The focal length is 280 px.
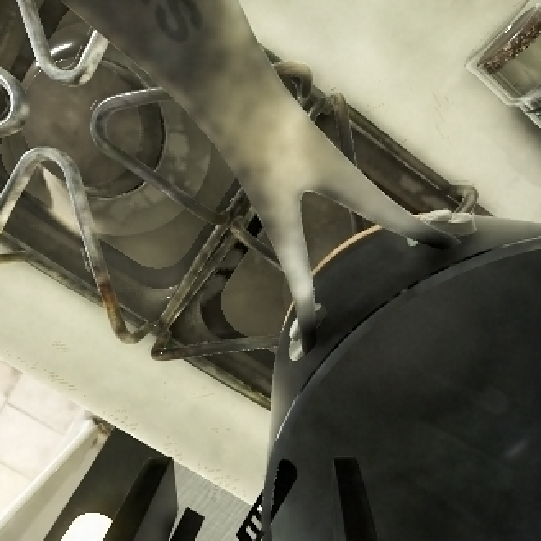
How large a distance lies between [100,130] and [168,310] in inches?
4.83

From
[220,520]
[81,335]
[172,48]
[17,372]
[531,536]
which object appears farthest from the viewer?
[17,372]

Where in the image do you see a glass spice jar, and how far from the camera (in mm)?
(522, 64), 123 mm

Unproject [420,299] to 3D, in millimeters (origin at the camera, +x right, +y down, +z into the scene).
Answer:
(84, 14, 147)

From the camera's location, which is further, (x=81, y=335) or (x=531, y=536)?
(x=81, y=335)

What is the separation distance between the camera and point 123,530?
71 millimetres

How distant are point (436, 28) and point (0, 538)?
1.542 meters

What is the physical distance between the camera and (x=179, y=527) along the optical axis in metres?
0.096

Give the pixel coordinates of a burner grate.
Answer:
[251,343]

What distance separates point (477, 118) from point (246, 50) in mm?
200

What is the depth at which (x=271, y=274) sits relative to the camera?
227 mm

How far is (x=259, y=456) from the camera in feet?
0.803

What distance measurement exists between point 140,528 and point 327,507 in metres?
0.107

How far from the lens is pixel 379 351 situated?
0.516 feet

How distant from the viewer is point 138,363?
23.5 cm

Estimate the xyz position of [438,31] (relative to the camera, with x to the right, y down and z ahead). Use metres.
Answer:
(0.108, -0.153, 0.150)

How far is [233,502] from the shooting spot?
18.69 inches

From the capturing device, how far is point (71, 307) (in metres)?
0.227

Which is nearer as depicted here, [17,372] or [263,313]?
[263,313]
